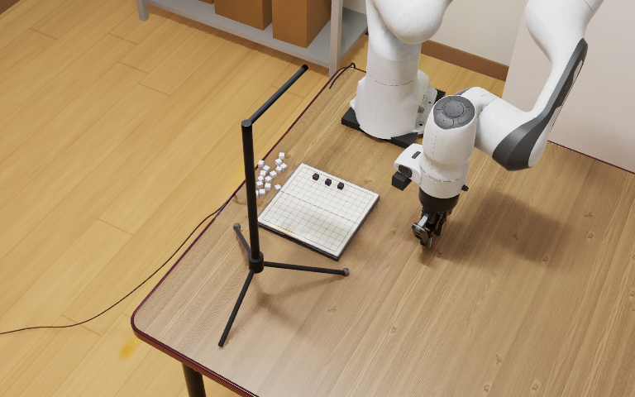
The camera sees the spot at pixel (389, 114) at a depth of 1.72 m.
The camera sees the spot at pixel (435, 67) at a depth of 3.14 m.
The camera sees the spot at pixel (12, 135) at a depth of 2.84 m.
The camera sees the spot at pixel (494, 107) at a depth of 1.36 m.
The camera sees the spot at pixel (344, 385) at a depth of 1.37 m.
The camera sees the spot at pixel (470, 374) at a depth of 1.38 m.
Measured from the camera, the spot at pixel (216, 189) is 2.68 m away.
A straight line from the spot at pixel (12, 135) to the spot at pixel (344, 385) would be 1.94 m long.
